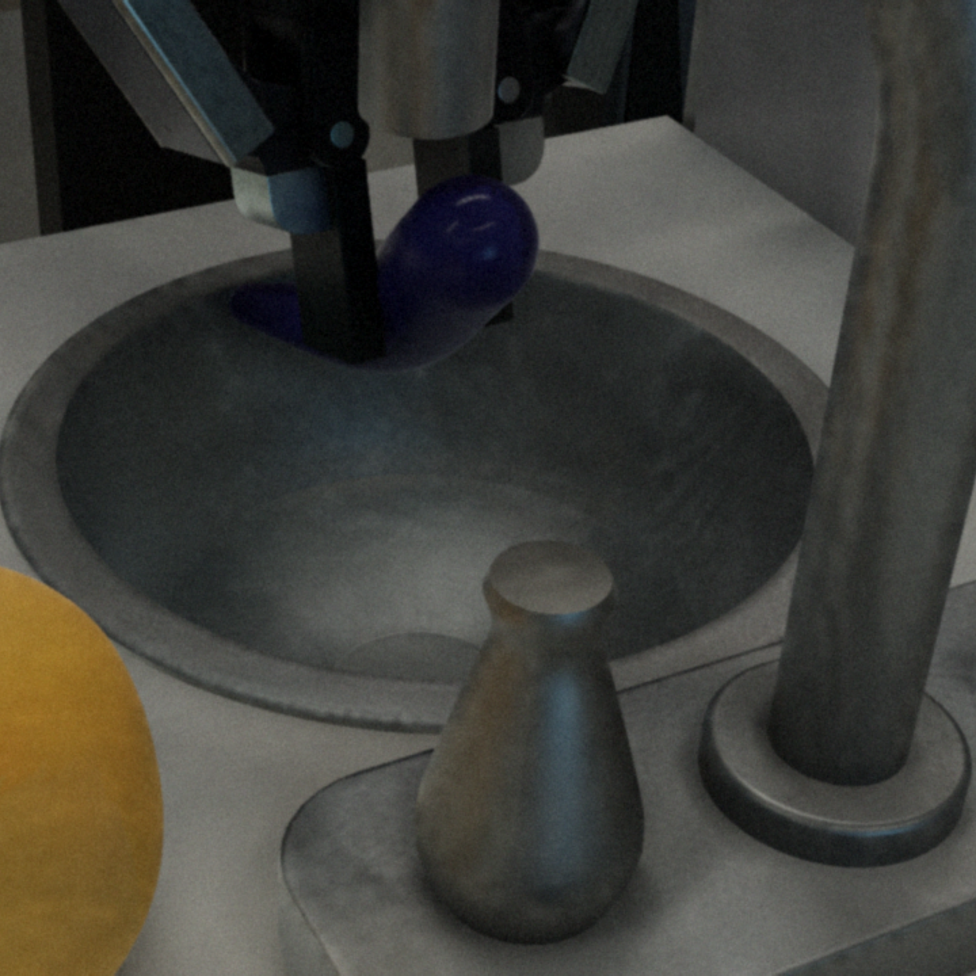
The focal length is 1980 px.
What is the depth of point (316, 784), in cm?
29.9
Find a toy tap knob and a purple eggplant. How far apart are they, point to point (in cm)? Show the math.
Toy tap knob: at (563, 828), depth: about 24.0 cm
Purple eggplant: at (422, 277), depth: about 34.4 cm
Difference in the image plane: about 7.9 cm
Depth difference = 34.4 - 24.0 = 10.4 cm
Straight-line distance = sqrt(difference in the image plane^2 + depth difference^2) = sqrt(7.9^2 + 10.4^2) = 13.1 cm
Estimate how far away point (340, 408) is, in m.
0.439
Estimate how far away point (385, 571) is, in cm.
43.3
